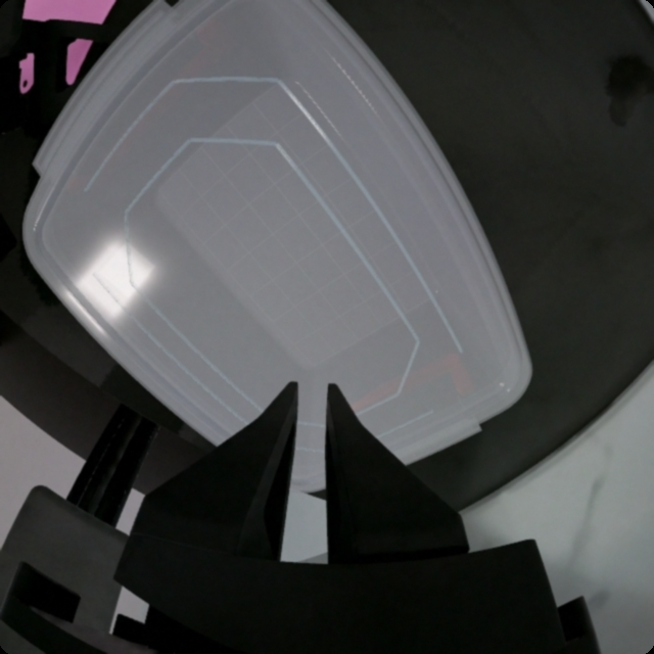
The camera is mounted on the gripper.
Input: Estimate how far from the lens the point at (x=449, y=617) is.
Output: approximately 2.9cm
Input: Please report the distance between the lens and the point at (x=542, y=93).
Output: approximately 12.4cm
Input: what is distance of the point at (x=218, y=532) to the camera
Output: approximately 3.9cm
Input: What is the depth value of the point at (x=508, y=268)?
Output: approximately 18.8cm
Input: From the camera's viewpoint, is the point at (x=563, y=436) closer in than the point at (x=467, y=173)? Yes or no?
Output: no
